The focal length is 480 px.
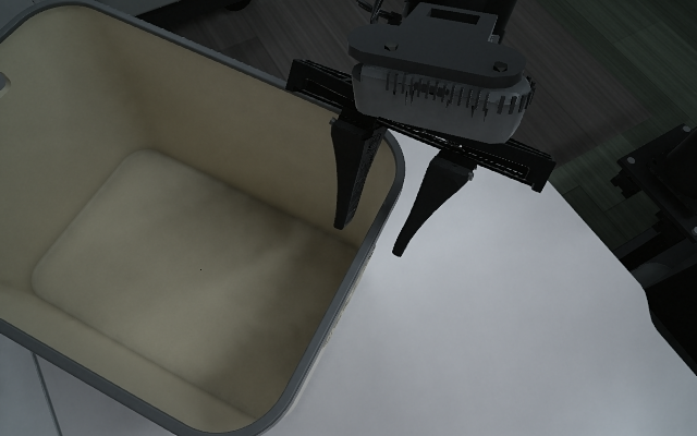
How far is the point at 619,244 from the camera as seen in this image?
4.528 ft

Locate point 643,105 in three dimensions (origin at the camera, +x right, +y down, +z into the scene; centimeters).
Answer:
(98.6, -37.7, 160.3)

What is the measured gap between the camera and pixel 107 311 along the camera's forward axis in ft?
1.66

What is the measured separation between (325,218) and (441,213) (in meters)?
0.14

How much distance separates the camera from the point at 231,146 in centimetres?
49.5

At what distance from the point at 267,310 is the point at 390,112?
0.35m

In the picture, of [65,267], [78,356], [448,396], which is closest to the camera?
[78,356]

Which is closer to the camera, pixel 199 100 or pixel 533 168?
pixel 533 168

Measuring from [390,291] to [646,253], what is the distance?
655mm

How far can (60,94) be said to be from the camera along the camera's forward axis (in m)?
0.46

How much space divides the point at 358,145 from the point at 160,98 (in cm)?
29.6

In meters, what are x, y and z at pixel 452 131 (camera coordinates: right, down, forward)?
(0.045, -0.037, 0.207)

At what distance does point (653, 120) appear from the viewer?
5.174 feet

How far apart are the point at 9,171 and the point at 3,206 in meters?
0.04

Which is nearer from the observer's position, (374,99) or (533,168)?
(374,99)

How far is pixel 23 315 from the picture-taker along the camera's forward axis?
1.179ft

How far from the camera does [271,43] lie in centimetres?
167.2

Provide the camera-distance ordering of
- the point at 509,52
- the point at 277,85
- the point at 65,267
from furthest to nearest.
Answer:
the point at 65,267, the point at 277,85, the point at 509,52

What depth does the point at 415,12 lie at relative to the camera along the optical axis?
0.23 m

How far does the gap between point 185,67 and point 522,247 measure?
0.41 m

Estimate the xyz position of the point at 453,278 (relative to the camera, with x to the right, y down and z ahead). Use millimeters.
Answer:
(118, 68, 537)

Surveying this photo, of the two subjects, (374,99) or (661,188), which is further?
(661,188)

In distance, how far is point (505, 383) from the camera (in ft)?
1.61
